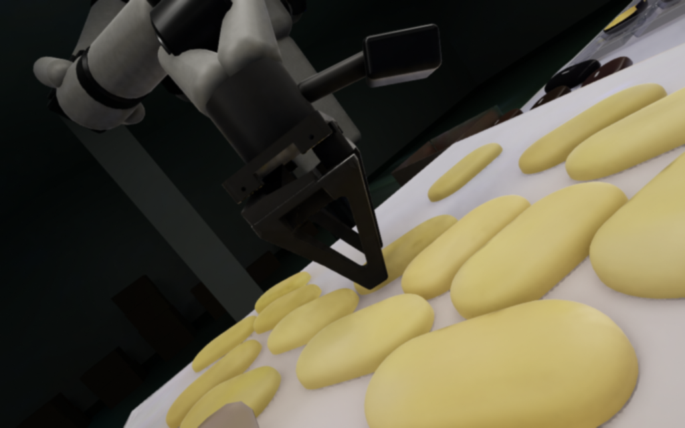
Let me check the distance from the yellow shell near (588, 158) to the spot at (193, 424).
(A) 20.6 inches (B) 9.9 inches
B
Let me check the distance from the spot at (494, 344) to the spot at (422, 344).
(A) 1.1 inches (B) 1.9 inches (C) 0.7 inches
A
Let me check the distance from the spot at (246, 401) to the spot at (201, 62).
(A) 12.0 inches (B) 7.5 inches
B
